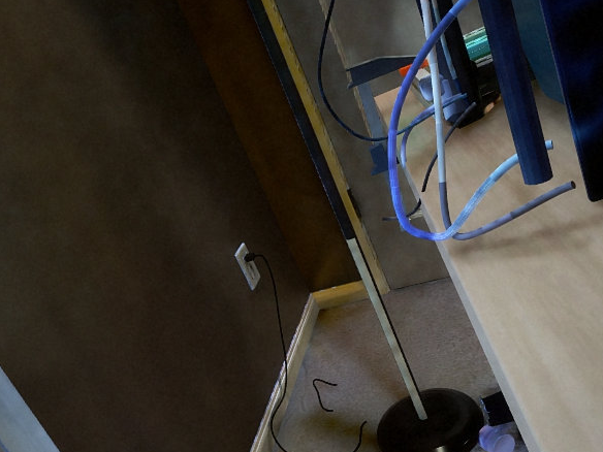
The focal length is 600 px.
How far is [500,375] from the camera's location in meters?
0.296

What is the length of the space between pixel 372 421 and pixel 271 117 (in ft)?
2.814

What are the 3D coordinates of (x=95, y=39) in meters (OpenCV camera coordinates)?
(-0.419, -0.376, 1.207)

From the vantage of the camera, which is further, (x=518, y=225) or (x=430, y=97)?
(x=430, y=97)

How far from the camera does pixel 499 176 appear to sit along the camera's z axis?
359mm

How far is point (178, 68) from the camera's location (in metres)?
1.508

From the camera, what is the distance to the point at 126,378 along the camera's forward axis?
3.281ft

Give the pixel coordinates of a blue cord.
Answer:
(443,25)

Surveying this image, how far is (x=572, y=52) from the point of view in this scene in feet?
1.180

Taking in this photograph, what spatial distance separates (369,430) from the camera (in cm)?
132.3

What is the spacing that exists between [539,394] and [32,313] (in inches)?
30.52

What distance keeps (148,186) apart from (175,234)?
120 millimetres

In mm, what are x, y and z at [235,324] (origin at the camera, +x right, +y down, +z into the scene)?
(-159, 236, 1411)

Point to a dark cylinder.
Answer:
(513, 78)

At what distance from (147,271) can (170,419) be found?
0.284 meters

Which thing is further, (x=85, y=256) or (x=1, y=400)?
(x=85, y=256)

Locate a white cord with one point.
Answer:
(431,57)

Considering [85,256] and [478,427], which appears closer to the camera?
[85,256]

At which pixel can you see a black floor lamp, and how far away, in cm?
(432,422), 122.0 cm

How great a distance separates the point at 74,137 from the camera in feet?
3.470

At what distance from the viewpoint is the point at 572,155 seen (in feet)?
1.541
